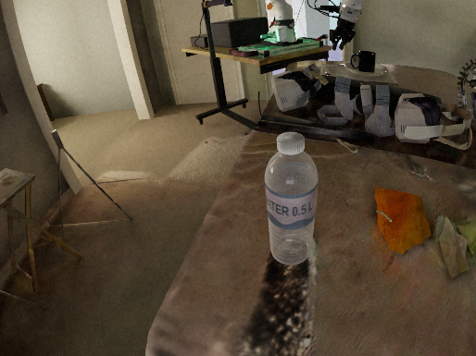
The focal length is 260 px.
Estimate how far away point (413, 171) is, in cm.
47.1
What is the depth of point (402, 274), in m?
0.297
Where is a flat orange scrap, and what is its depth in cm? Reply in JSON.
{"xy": [401, 214], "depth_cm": 36.6}
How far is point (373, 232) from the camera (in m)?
0.370
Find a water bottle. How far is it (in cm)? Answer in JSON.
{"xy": [283, 170], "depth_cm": 26.3}
